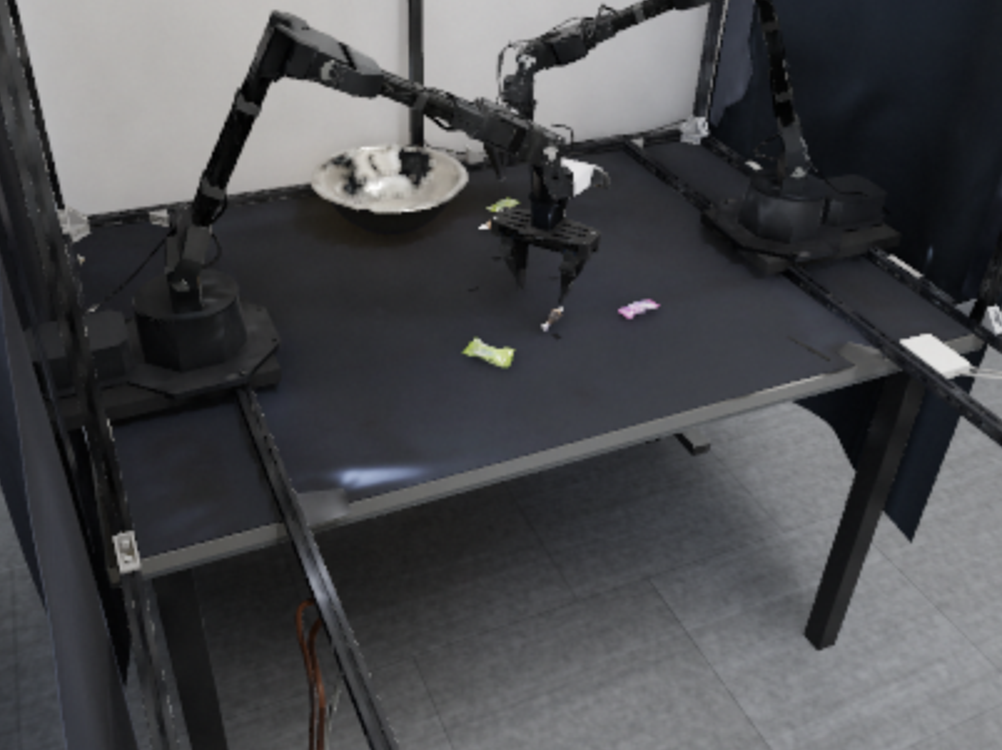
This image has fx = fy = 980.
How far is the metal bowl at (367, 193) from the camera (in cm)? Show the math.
True span: about 23.4 cm
Opposite edges: (314, 189), (462, 189)
Apparent span = 462 - 314 = 148 px
Depth = focal length * true span / apparent span = 980 * 23.4 / 148 = 154.9 cm
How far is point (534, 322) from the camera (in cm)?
139.9
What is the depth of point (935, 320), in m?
1.45
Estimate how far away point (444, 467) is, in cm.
114.0
